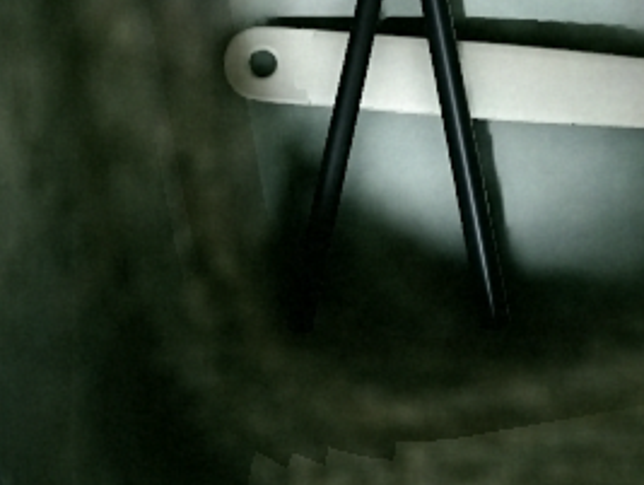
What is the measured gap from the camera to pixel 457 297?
16.76 inches

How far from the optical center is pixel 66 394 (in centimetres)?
29.5

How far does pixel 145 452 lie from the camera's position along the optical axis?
1.144ft

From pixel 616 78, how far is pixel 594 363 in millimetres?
84

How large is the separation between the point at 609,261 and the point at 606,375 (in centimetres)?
3.3

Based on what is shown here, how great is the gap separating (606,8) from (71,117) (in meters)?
0.159

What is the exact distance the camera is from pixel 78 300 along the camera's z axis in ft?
1.061

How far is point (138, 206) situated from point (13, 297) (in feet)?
0.431

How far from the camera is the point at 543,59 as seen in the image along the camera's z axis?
399 mm

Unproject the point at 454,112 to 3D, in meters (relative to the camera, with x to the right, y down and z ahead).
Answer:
(0.035, -0.035, 0.392)

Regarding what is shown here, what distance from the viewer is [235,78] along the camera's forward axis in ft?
1.305

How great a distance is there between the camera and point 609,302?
0.429 meters

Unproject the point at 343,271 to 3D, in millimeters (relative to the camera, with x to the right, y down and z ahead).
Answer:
(6, 8, 421)

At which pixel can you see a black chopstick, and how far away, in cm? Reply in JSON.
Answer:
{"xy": [490, 310], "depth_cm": 40.4}

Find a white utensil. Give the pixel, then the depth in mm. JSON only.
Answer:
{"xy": [502, 92], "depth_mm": 399}

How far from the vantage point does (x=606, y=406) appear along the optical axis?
1.398 feet
